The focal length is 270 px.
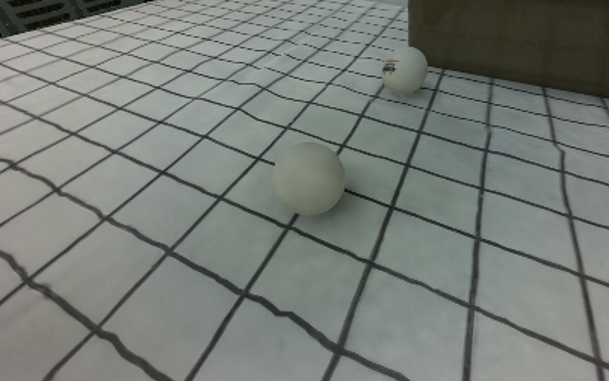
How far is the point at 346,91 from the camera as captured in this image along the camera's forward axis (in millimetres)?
244

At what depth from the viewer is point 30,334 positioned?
12.3cm

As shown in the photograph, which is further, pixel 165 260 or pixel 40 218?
pixel 40 218

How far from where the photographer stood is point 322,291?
12.7cm

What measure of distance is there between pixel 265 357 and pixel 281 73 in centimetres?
24.8

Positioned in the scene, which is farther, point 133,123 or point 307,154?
point 133,123

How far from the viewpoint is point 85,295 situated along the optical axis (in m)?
0.133

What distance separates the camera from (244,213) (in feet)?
0.521

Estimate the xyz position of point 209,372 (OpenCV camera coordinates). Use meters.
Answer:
(-0.036, 0.070, 0.110)

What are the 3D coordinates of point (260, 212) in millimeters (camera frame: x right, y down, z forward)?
(-24, 12, 159)

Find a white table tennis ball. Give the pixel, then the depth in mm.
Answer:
(401,80), 220 mm

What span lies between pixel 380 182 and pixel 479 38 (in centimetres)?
19.0

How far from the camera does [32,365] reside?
11.6 centimetres

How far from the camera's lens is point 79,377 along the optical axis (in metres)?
0.112

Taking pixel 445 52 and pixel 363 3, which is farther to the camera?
pixel 363 3

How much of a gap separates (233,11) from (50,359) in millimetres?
470

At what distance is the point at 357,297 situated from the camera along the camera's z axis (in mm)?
124

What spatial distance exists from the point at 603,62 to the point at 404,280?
269 mm
